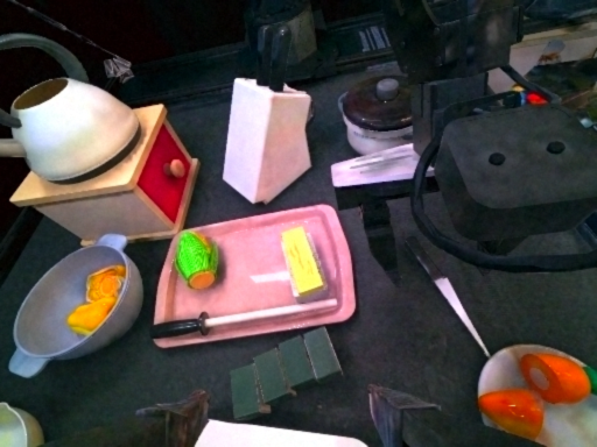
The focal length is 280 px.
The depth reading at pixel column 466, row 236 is 11.7 centimetres.
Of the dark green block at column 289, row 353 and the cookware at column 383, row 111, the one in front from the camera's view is the dark green block.
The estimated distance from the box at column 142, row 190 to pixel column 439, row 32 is 32.1 centimetres.
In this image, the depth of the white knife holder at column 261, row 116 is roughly 31.4 centimetres.
